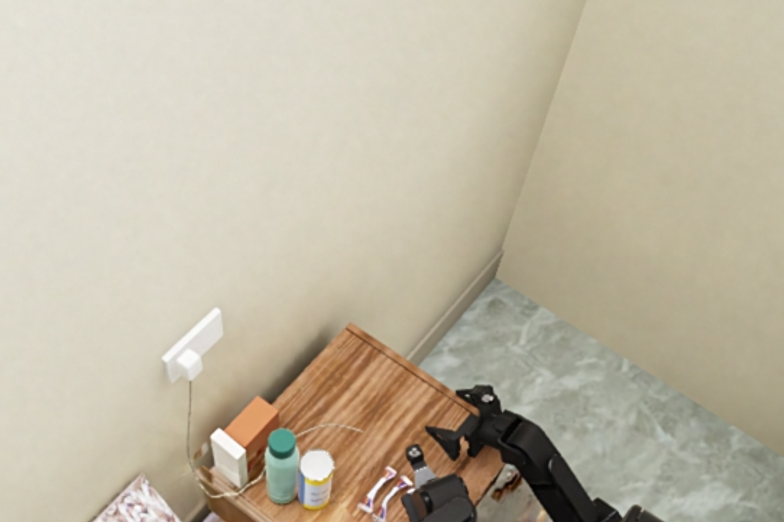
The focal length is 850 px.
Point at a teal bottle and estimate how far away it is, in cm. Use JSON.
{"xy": [284, 472], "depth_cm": 143.0}
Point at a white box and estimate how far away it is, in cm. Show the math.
Pixel: (226, 457)
Edge pixels: (211, 442), (247, 473)
Apparent span = sqrt((247 - 211)^2 + (473 - 442)^2) = 48 px
True span: about 8.8 cm
Distance from the camera = focal length * true span / apparent span = 850 * 8.8 / 48 = 155.8 cm
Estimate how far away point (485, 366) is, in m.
2.74
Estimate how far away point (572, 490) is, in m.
1.49
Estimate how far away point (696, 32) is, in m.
1.91
